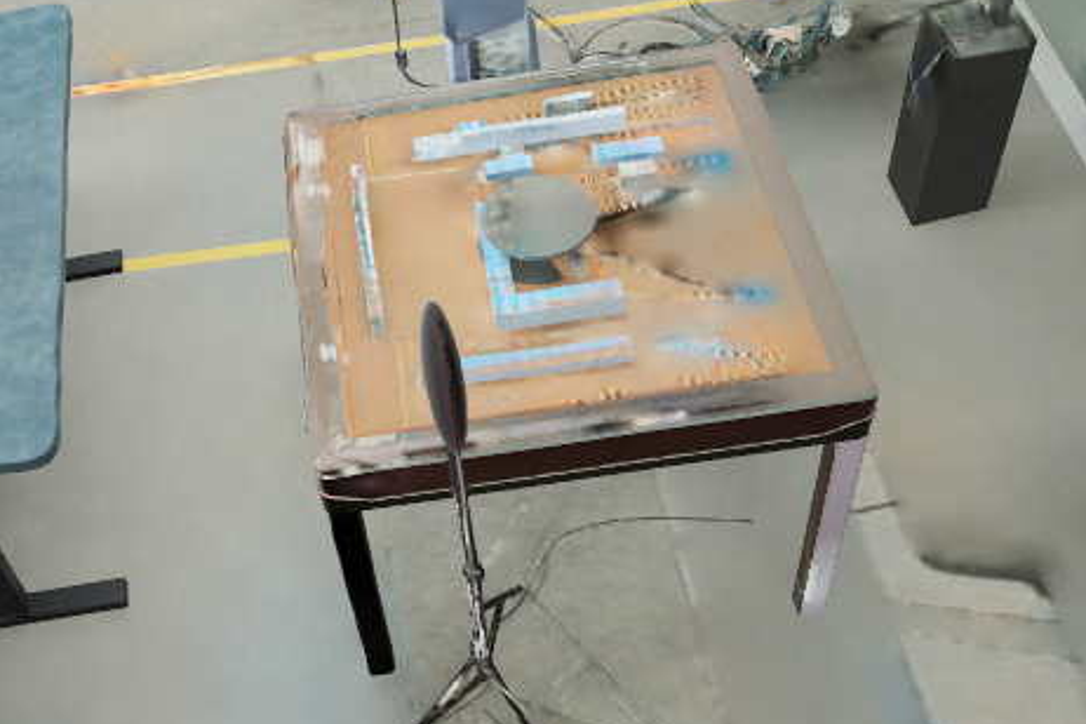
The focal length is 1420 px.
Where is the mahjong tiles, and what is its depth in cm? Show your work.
Location: (624, 151)
Endpoints: (592, 155), (662, 147)
Apparent size = sqrt((662 - 592)^2 + (155 - 147)^2) = 70 px
Actual size ≈ 14.2 cm
Depth = focal length * actual size / apparent size = 1420 * 14.2 / 70 = 288.1 cm
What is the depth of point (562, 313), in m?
2.642
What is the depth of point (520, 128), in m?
2.940
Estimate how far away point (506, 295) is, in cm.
269.3
